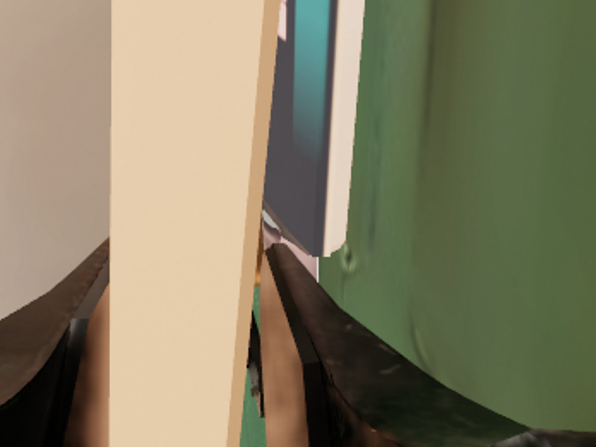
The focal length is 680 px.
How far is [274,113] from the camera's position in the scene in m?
0.363

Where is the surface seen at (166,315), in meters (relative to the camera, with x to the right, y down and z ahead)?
(-0.019, 0.013, 0.097)

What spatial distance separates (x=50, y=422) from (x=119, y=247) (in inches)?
0.95

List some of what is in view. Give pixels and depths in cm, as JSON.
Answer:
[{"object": "plain wooden bat", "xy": [178, 182], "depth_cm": 8.7}]

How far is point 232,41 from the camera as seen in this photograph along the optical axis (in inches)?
3.17

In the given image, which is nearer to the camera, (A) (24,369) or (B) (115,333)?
(A) (24,369)

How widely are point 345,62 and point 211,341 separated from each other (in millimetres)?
227

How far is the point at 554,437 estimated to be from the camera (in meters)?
0.037

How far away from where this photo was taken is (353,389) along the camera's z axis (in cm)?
8.2

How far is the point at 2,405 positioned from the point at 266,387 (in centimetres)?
7.6

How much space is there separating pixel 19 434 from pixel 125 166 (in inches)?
1.37

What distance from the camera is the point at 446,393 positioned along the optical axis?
0.083 m

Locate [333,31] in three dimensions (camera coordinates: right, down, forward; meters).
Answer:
(0.015, -0.084, 0.295)

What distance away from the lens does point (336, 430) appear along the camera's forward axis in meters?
0.083

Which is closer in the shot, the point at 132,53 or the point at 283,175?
the point at 132,53

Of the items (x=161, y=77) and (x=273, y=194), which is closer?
(x=161, y=77)

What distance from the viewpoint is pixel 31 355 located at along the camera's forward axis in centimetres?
8.2

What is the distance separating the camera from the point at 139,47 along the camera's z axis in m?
0.080
